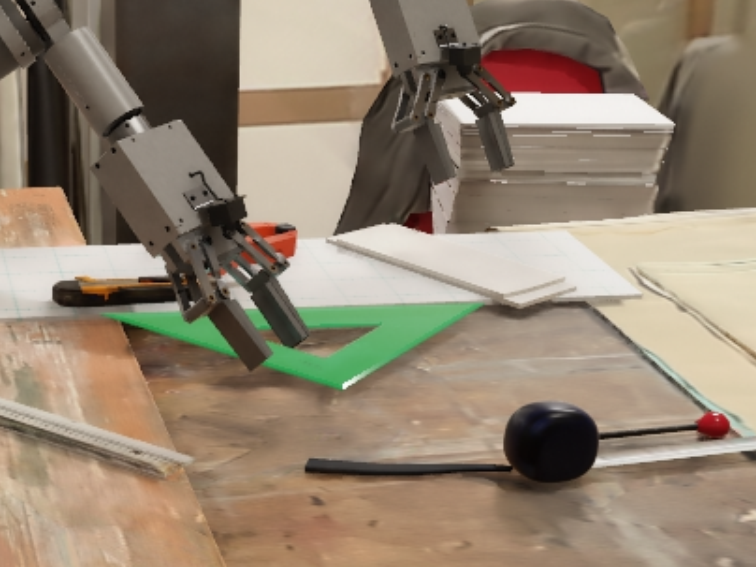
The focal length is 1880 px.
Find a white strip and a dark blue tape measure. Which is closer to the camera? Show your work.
White strip: pixel (463, 262), depth ≈ 178.1 cm
Dark blue tape measure: pixel (551, 451), depth ≈ 134.2 cm
Depths: 134.2 < 178.1
Answer: dark blue tape measure
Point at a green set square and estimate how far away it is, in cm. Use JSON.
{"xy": [408, 328], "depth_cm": 161.6}
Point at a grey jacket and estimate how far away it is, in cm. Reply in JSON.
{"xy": [545, 23], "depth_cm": 274.9}
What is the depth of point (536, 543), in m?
1.274
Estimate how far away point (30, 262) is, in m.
1.783
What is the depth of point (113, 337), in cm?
161.0
